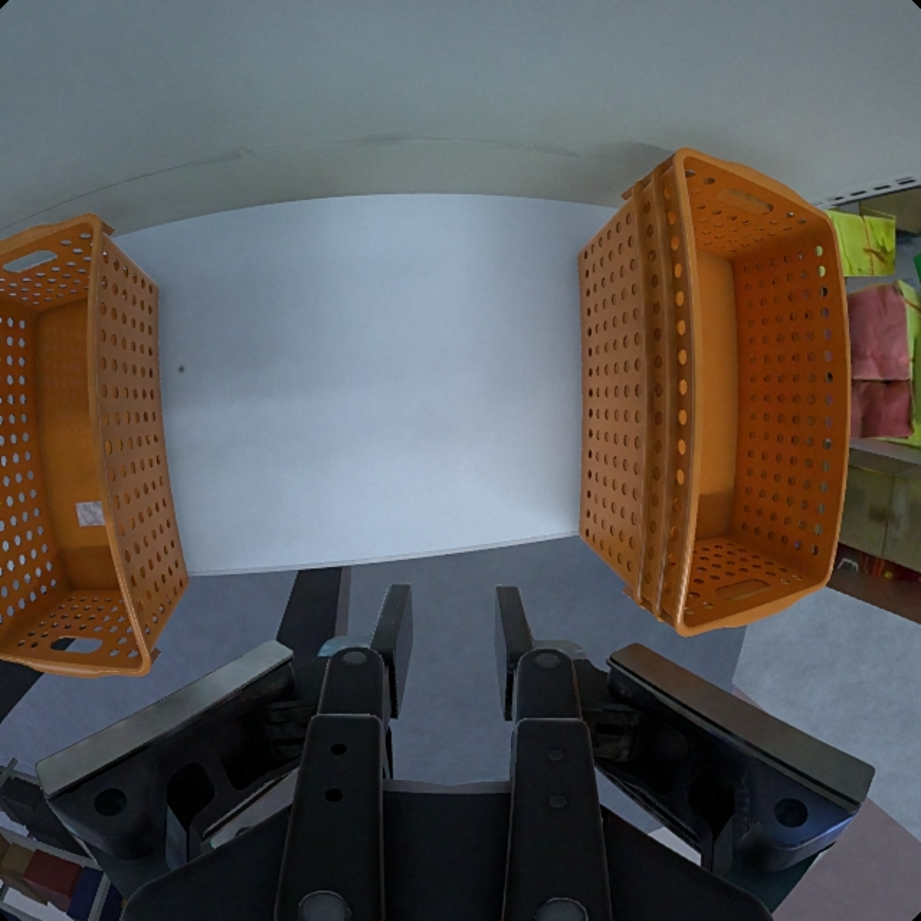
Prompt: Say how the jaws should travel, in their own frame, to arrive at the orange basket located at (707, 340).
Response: right by 8.2 inches, up by 4.3 inches, forward by 8.5 inches

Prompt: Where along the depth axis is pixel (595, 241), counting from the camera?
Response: about 11.7 inches

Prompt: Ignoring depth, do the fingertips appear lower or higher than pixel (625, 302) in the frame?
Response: lower

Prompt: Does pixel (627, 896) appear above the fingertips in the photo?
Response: no

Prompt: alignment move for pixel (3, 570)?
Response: left by 13.6 inches, down by 2.0 inches

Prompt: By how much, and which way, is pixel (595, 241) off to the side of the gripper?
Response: right by 4.1 inches

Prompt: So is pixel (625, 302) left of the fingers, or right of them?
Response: right

